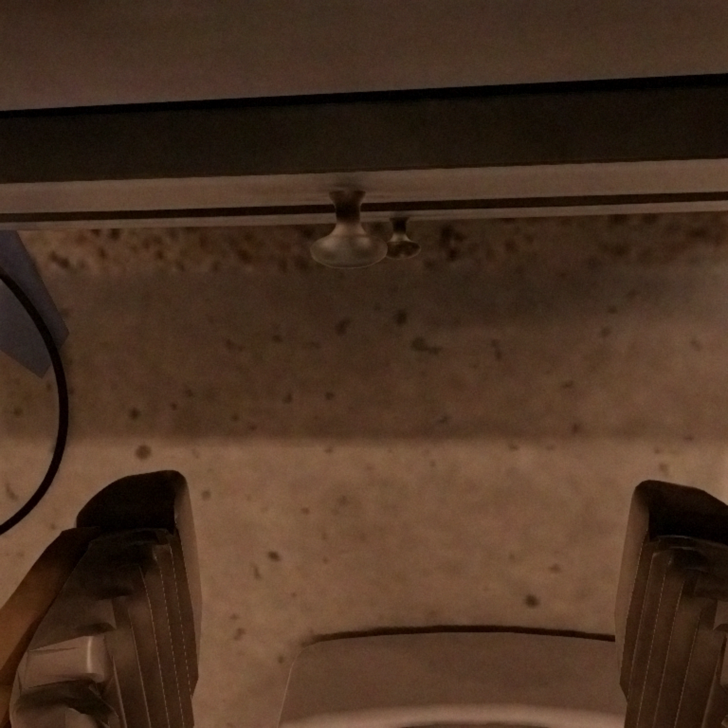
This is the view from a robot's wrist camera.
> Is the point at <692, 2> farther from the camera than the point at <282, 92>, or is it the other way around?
point at <282, 92>
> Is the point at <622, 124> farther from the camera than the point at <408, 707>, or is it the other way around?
point at <408, 707>
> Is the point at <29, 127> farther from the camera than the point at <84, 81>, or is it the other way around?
point at <29, 127>
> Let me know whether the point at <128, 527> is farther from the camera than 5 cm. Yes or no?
yes
